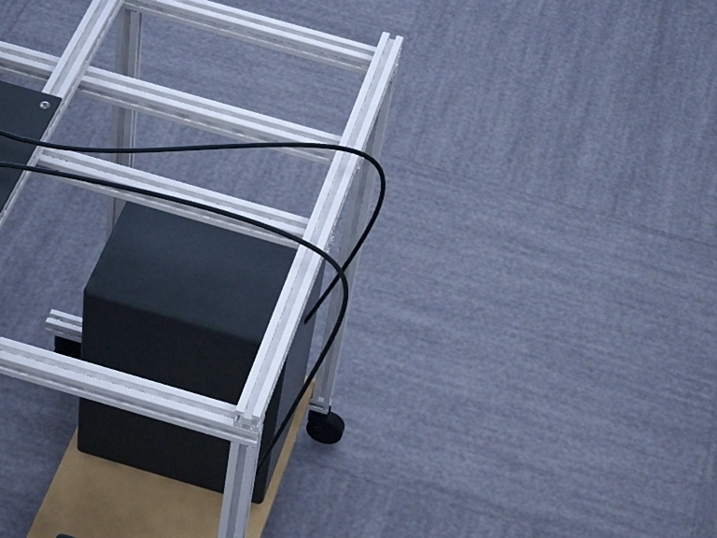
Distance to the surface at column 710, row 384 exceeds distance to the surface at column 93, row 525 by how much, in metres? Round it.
Approx. 0.4m.
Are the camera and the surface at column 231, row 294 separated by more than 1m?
Yes.
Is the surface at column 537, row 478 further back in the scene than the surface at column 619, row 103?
No.
